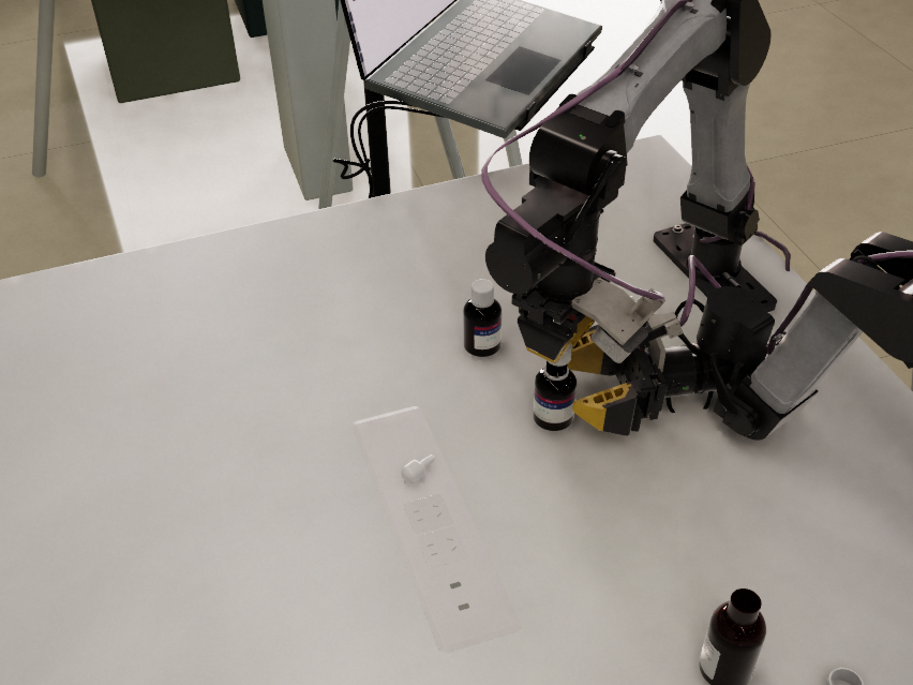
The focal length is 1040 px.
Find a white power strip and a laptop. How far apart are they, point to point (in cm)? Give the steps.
White power strip: pixel (401, 449), depth ≈ 120.2 cm
Laptop: pixel (500, 59), depth ≈ 160.3 cm
Difference in the image plane ≈ 59.1 cm
Depth difference = 160.3 - 120.2 = 40.1 cm
Straight-line distance = √(difference in the image plane² + depth difference²) = √(59.1² + 40.1²) = 71.4 cm
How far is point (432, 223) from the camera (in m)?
1.52
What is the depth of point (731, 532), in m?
1.09
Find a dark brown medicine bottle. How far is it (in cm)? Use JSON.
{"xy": [557, 383], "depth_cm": 116.9}
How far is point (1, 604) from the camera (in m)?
1.08
